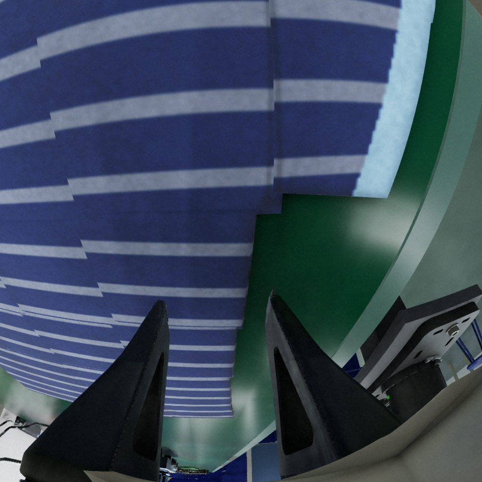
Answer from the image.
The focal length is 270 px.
**Please check if the fingers are aligned to the spot at 100,185 within 2 inches. (yes/no)**
No.

**Tell me how far into the scene the spot at 100,185 sits, measured from the camera. No need to be exact.**
Approx. 4 inches.

